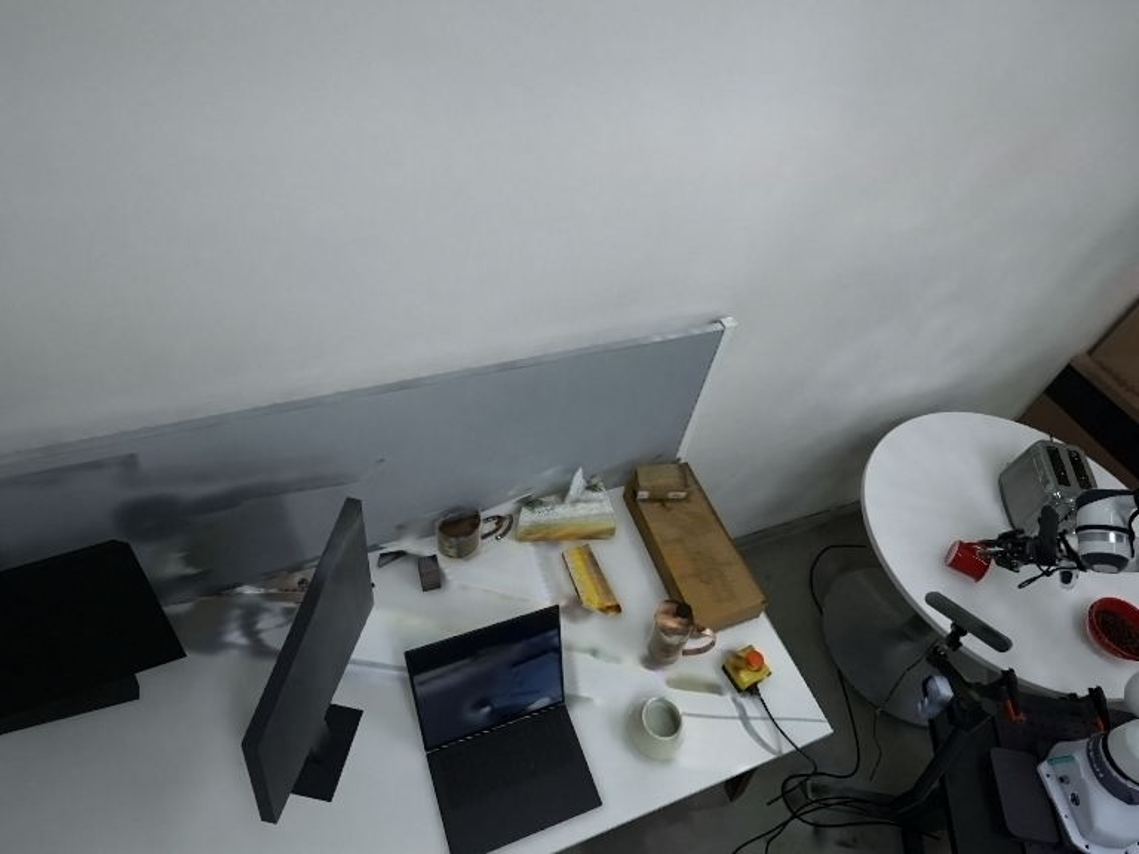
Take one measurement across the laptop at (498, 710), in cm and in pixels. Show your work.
True size ≈ 42.3 cm
Opposite edges: (481, 628), (526, 836)
Size in the image = sqrt((526 - 481)^2 + (836 - 628)^2) = 213 px
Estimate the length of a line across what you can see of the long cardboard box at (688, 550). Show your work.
True size ≈ 20.3 cm
Opposite edges: (655, 566), (727, 532)
Size in the image = sqrt((727 - 655)^2 + (566 - 532)^2) = 80 px
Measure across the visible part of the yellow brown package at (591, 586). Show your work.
True size ≈ 19.1 cm
Opposite edges: (572, 548), (606, 616)
Size in the image = sqrt((606 - 572)^2 + (616 - 548)^2) = 76 px
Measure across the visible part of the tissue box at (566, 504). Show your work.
True size ≈ 22.3 cm
Opposite edges: (523, 504), (610, 504)
Size in the image = 610 - 523 = 87 px
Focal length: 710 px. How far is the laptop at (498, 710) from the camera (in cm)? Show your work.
Distance from the camera = focal length * true size / size in the image = 710 * 42.3 / 213 = 141.0 cm
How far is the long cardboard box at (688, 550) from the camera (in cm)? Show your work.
Distance from the camera = focal length * true size / size in the image = 710 * 20.3 / 80 = 180.2 cm
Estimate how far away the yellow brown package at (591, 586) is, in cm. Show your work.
Distance from the camera = focal length * true size / size in the image = 710 * 19.1 / 76 = 178.4 cm
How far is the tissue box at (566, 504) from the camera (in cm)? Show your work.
Distance from the camera = focal length * true size / size in the image = 710 * 22.3 / 87 = 182.0 cm
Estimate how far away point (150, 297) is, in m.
1.077
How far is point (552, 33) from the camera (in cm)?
100.0
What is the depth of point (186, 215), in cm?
100.4
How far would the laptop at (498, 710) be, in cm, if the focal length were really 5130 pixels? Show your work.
Distance from the camera = focal length * true size / size in the image = 5130 * 42.3 / 213 = 1018.8 cm
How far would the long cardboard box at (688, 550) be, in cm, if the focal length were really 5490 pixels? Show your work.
Distance from the camera = focal length * true size / size in the image = 5490 * 20.3 / 80 = 1393.1 cm
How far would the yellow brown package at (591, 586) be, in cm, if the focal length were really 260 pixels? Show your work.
Distance from the camera = focal length * true size / size in the image = 260 * 19.1 / 76 = 65.3 cm
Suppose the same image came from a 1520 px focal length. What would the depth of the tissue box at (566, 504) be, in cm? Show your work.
Distance from the camera = focal length * true size / size in the image = 1520 * 22.3 / 87 = 389.6 cm
